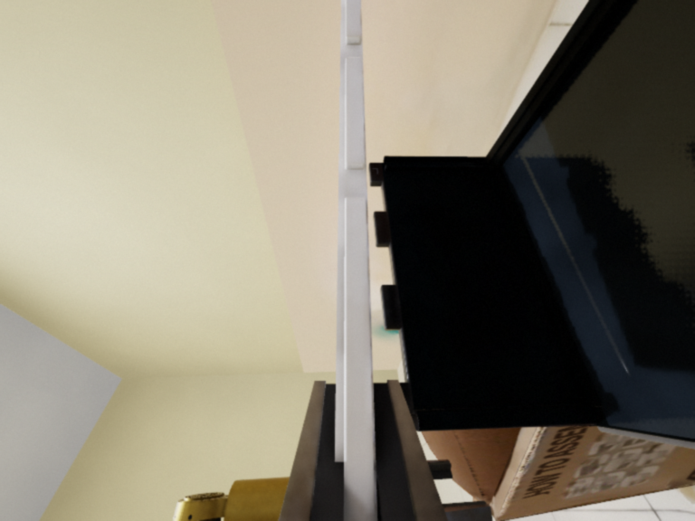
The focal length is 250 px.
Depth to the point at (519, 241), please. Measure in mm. I'd estimate 340 mm.
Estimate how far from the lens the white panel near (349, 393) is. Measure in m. Close to 0.070 m.
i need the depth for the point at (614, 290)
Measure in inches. About 9.0 in from the camera.
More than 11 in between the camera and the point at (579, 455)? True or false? True.
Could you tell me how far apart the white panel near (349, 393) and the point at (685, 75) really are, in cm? I get 32.1 cm.
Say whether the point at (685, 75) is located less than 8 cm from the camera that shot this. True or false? False.
